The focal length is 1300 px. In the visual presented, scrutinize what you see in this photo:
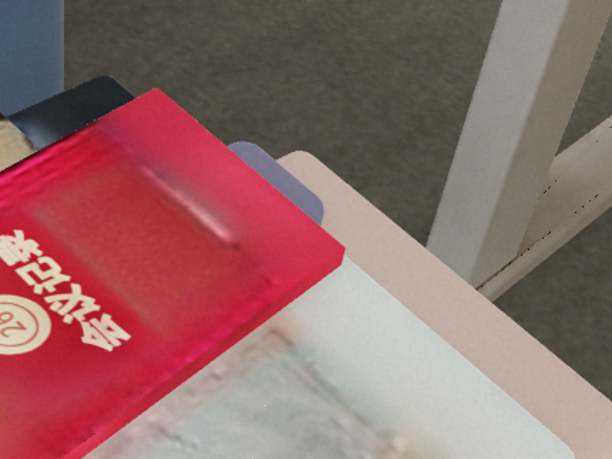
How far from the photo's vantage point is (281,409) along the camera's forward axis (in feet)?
2.033

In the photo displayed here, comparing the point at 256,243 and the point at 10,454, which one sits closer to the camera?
the point at 10,454

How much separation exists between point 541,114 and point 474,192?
94mm

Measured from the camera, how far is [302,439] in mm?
610

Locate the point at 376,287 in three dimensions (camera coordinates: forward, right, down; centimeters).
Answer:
(67.8, 3.7, 3.0)

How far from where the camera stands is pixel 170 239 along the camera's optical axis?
663 mm

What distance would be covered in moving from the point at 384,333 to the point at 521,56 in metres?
0.344

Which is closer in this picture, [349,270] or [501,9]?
[349,270]

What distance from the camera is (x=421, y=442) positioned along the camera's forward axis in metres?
0.618

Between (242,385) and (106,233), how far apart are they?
0.107m

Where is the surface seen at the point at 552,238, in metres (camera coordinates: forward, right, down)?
(1.187, 0.226, 0.008)

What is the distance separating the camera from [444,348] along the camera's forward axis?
657 mm

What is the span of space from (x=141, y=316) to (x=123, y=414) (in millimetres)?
56

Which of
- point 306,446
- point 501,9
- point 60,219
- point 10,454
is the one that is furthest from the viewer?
point 501,9

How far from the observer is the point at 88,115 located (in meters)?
0.796

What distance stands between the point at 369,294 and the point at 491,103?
345mm

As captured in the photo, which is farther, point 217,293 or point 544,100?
point 544,100

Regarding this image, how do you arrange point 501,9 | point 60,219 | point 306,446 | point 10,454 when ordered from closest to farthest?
point 10,454
point 306,446
point 60,219
point 501,9

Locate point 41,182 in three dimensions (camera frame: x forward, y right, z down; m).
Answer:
(0.677, -0.136, -0.024)

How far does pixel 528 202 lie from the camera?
108.8cm

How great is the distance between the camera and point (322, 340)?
2.134ft

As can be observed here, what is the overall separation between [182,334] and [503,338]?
0.592 ft

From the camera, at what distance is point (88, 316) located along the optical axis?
624 mm
